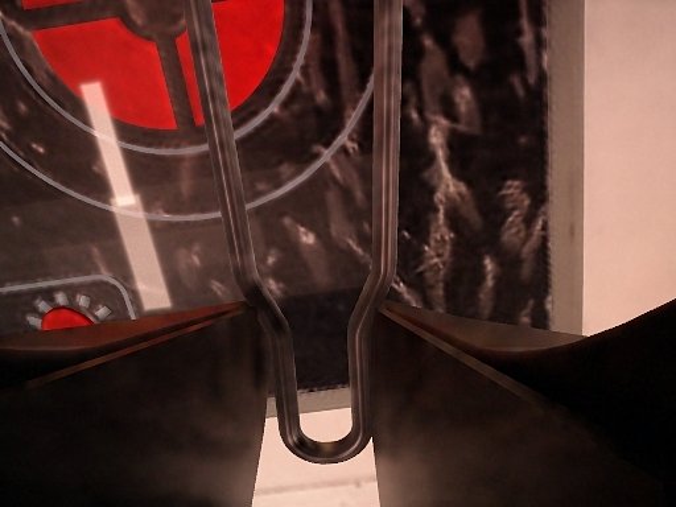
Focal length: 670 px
How much depth separates the spot at pixel [639, 369] from the spot at pixel [69, 5]? Give it in centimetres. Leave out the unit.
Answer:
11.1
In three-dimensional space, how far apart are the spot at pixel [629, 247] and the spot at pixel [608, 177]? Give it in centimetres. Leave out the unit.
Answer:
1.9
So is the spot at pixel [221, 161] further from the camera than 4 centimetres, would you say? Answer yes or no.
Answer:
yes
Checking: how far is the spot at pixel [456, 293] from my camera right now? Give it in centimetres. Leave out the unit.
Answer:
15.8
